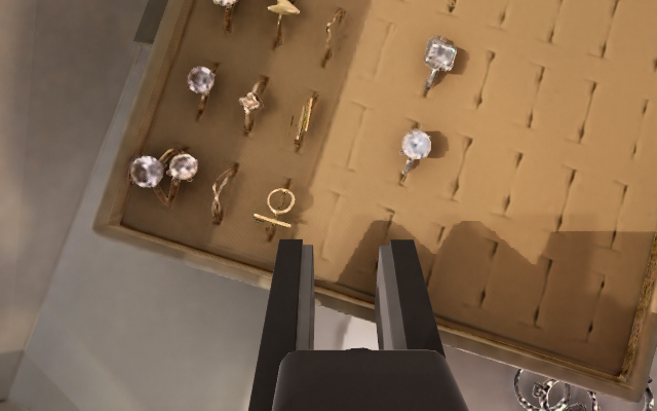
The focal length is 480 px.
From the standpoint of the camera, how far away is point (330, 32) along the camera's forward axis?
0.17 m

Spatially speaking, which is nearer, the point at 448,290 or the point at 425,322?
the point at 425,322

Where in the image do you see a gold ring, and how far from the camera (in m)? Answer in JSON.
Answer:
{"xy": [280, 7], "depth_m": 0.175}

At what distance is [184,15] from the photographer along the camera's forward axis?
17.8 cm

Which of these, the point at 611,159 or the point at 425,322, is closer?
the point at 425,322

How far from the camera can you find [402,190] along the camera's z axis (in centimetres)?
17.6

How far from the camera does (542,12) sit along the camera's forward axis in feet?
0.60

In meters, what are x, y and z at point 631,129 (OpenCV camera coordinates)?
(0.112, -0.028, 0.178)

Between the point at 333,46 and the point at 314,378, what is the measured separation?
0.15 meters

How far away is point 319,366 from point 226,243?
117 mm

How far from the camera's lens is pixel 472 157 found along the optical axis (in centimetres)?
17.7

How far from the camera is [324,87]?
0.18m

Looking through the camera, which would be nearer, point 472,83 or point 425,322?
point 425,322

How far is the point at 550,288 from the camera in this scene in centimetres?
17.1

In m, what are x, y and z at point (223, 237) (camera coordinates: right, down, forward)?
(-0.038, 0.012, 0.175)

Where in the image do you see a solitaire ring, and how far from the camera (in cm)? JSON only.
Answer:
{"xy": [420, 143], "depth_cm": 16.5}

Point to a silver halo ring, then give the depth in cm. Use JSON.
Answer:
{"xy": [445, 52], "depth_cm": 16.9}

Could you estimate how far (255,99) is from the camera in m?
0.17

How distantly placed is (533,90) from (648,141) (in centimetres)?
4.6

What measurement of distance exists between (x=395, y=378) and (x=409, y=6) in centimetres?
15.9

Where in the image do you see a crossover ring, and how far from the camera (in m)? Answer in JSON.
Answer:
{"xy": [227, 178], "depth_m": 0.170}
